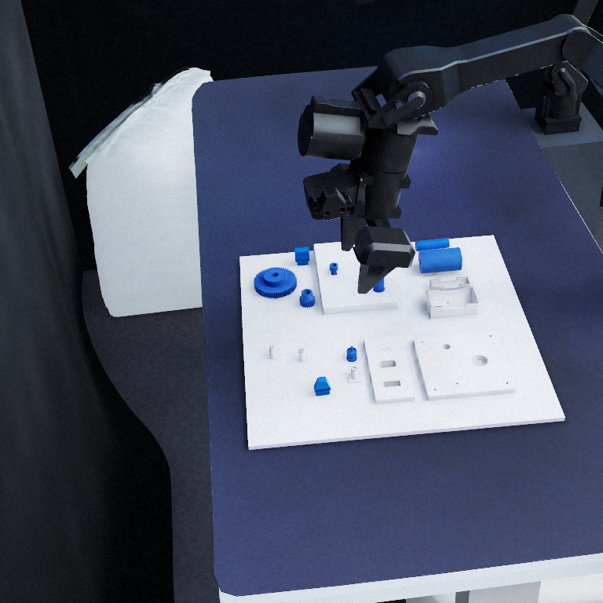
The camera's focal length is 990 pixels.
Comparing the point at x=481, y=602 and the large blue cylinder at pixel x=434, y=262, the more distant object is the large blue cylinder at pixel x=434, y=262.
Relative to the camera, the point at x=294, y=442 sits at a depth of 1.19 metres.
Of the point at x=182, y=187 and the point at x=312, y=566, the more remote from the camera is the point at x=182, y=187.
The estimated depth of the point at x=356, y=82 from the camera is 1.92 metres.
